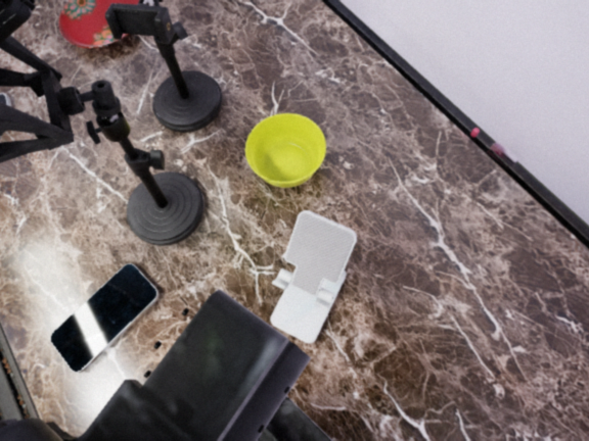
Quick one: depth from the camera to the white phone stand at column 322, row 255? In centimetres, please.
46.7 centimeters

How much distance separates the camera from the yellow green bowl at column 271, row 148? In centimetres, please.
66.8 centimeters

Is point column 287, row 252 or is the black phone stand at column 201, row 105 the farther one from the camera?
the black phone stand at column 201, row 105

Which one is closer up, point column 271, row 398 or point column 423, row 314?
point column 271, row 398

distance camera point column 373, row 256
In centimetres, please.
60.5 centimeters

